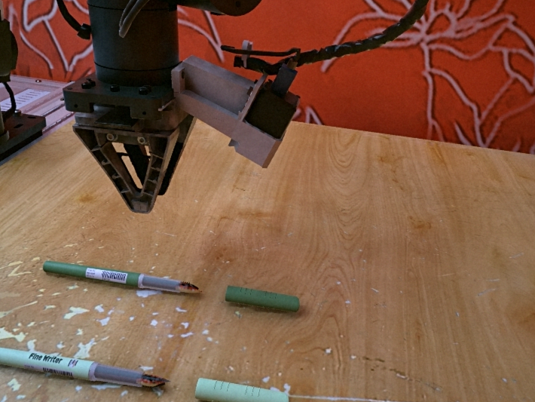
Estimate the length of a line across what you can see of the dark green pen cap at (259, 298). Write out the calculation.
True size ≈ 5.7 cm
Opposite edges: (226, 292), (299, 305)
Size in pixels = √((299 - 226)² + (305 - 292)²) = 74 px
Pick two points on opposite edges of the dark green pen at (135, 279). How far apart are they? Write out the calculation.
True size ≈ 12.6 cm
Opposite edges: (43, 264), (199, 290)
Size in pixels = √((199 - 43)² + (290 - 264)²) = 158 px
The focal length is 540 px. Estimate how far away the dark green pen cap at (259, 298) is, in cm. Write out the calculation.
Depth = focal length · true size / size in pixels = 540 · 5.7 / 74 = 41.6 cm
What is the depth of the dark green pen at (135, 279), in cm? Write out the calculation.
Depth = focal length · true size / size in pixels = 540 · 12.6 / 158 = 43.1 cm
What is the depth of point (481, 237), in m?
0.565
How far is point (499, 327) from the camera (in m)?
0.435
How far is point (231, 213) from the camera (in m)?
0.553
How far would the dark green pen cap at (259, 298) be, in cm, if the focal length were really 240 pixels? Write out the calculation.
Depth = focal length · true size / size in pixels = 240 · 5.7 / 74 = 18.5 cm
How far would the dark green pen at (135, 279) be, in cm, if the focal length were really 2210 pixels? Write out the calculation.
Depth = focal length · true size / size in pixels = 2210 · 12.6 / 158 = 176.2 cm
